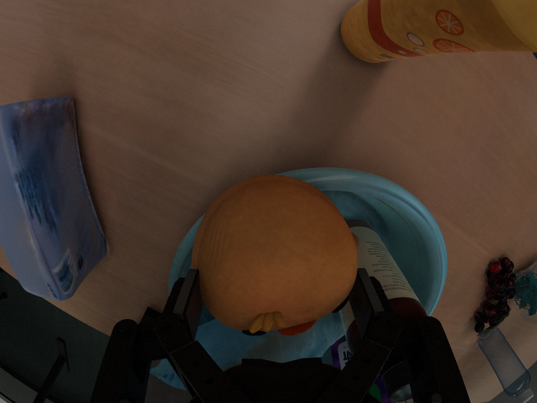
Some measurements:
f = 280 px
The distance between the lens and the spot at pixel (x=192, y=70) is 9 in.
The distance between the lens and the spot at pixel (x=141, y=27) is 8 in.
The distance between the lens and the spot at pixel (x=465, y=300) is 14 in.
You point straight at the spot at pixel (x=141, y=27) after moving 5 in to the left and 7 in up.
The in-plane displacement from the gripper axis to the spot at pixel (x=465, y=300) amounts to 13 in to the right and 8 in down.
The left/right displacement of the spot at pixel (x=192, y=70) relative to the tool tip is 3 in to the left.
